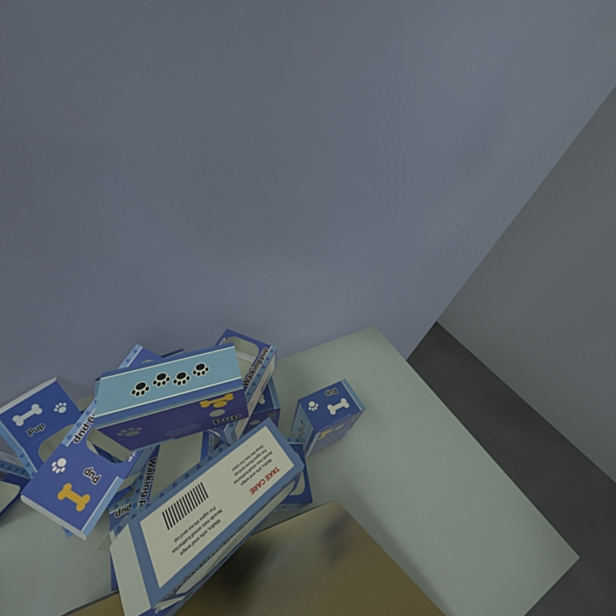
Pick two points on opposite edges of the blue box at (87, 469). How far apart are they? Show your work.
True size ≈ 11.6 cm
Edges: (57, 446), (116, 492)
Apparent size = √((116 - 57)² + (492 - 446)²) = 75 px
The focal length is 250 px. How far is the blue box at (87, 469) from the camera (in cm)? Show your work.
Depth = focal length · true size / apparent size = 250 · 11.6 / 75 = 38.7 cm
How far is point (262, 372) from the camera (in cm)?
46.6
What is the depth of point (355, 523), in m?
0.419
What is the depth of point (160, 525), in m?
0.253
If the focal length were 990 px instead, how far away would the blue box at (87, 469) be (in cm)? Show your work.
Depth = focal length · true size / apparent size = 990 · 11.6 / 75 = 153.1 cm
